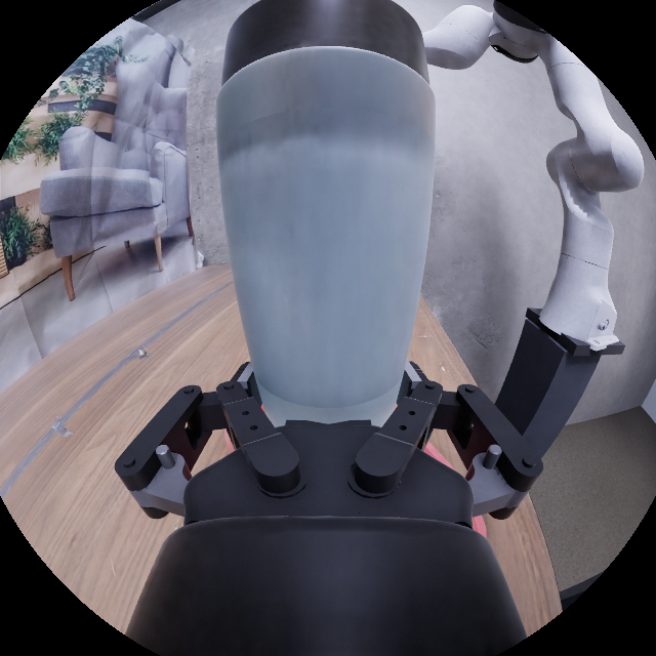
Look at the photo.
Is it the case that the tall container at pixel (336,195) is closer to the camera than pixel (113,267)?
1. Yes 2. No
1. Yes
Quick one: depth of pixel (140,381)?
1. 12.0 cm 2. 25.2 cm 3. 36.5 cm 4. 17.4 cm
2. 25.2 cm
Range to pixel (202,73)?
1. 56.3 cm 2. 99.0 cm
1. 56.3 cm
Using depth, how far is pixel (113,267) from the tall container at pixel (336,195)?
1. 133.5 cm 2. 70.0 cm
2. 70.0 cm
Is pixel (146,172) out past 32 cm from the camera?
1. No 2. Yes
2. Yes
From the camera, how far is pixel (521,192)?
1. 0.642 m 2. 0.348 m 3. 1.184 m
1. 0.642 m
